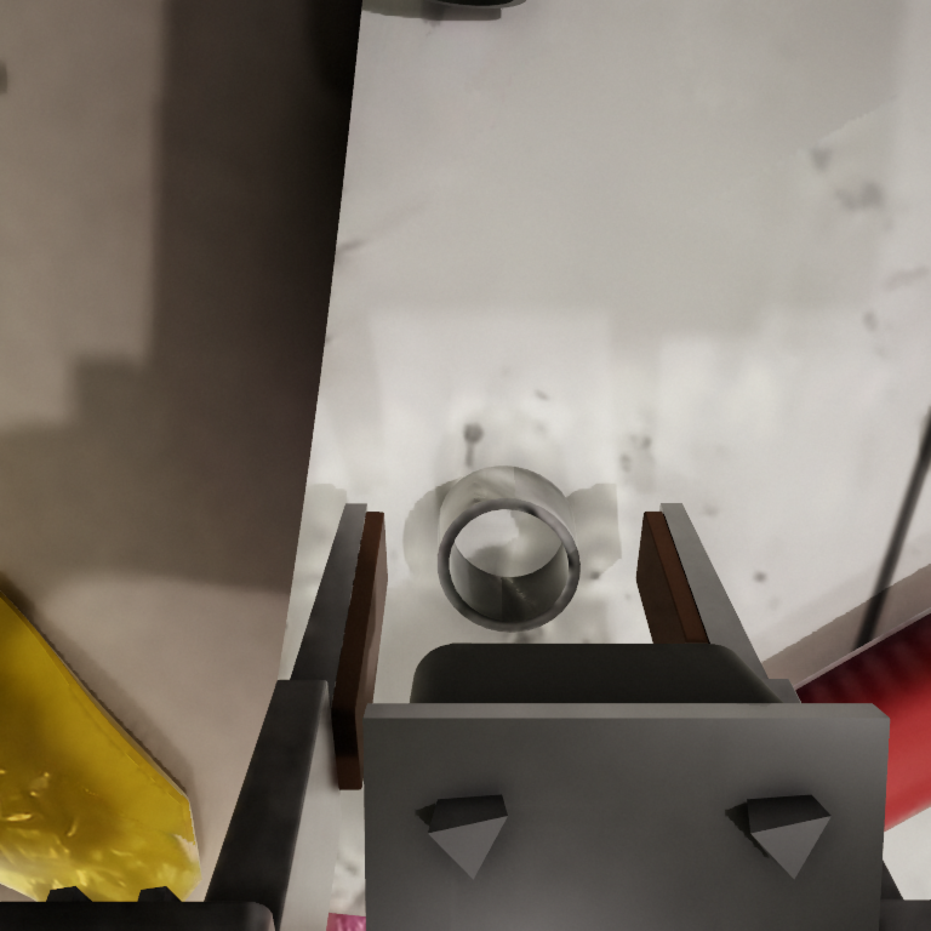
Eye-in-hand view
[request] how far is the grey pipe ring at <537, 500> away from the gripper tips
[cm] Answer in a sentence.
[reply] The gap from the gripper tips to the grey pipe ring at <537, 500> is around 0.9 cm.
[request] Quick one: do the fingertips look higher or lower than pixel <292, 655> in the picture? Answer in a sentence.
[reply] The fingertips are higher in the picture.
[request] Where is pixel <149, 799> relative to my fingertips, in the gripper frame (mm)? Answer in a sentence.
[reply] In the end effector's own frame, reaching pixel <149, 799> takes a move of 184 mm to the left, 316 mm down and 202 mm forward.
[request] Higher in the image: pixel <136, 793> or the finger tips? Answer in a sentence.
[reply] In the image, the finger tips appear higher than pixel <136, 793>.
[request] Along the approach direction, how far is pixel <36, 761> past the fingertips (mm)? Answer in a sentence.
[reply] In the gripper's forward direction, the gap from the tips to pixel <36, 761> measures 195 mm.
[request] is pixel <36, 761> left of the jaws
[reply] Yes.
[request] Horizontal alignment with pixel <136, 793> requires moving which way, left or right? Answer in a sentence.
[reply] Relative to the end effector, pixel <136, 793> falls on the left.
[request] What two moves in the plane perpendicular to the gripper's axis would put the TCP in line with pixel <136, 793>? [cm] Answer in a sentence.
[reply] In the end effector's frame, pointing the fingers straight at pixel <136, 793> calls for a shift of 19.0 cm to the left and 31.0 cm down.
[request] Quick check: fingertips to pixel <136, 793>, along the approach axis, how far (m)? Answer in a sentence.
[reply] The approach-axis offset between the TCP and pixel <136, 793> is 0.201 m.
